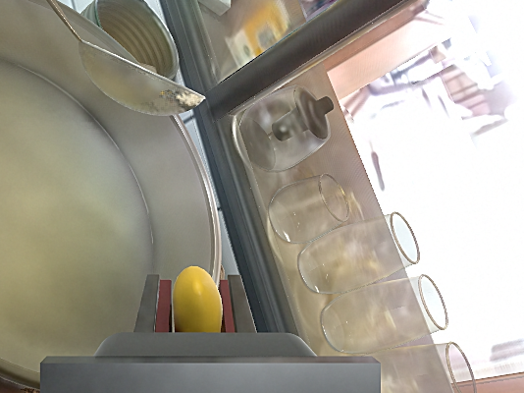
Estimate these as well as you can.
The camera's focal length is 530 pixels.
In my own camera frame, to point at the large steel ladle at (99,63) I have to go up.
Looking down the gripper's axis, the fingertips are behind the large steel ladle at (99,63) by 0.272 m.
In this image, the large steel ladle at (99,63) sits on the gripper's left.
